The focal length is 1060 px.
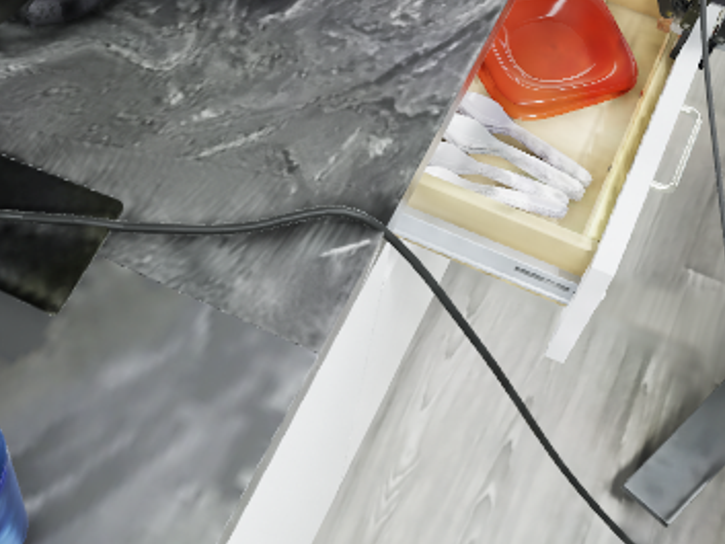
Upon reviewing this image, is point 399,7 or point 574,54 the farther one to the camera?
point 574,54

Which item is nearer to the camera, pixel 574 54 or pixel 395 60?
pixel 395 60

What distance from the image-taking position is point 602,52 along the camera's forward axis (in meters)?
1.105

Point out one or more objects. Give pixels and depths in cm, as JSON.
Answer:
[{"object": "red plate", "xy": [547, 29], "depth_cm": 112.3}]

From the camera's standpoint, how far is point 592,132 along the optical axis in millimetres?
1063

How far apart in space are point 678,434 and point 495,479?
27.6 centimetres

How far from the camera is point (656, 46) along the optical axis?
1130 mm

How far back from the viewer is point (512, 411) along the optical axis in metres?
1.680

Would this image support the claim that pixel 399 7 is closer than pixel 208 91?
No

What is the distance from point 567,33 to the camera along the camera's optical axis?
112.2 centimetres

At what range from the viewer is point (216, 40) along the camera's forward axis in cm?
88.2

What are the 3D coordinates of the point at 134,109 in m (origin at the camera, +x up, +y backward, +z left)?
(0.129, -0.837, 0.182)

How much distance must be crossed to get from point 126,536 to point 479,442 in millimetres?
1048

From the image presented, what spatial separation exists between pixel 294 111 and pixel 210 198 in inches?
4.19

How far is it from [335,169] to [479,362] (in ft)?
3.113

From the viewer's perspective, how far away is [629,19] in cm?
114.6

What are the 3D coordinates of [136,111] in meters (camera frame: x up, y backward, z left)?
(0.128, -0.836, 0.180)

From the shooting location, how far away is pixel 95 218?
2.518 feet
